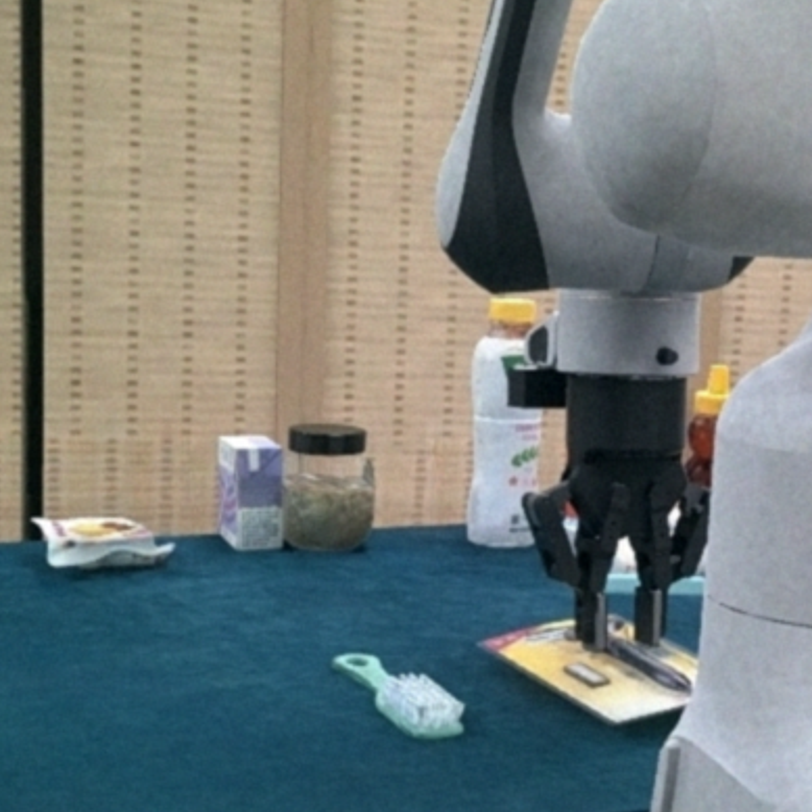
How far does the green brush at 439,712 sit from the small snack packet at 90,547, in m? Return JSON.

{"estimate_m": 0.45}

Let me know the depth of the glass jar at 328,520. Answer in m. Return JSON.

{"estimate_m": 1.39}

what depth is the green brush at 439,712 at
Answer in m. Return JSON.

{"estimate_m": 0.96}

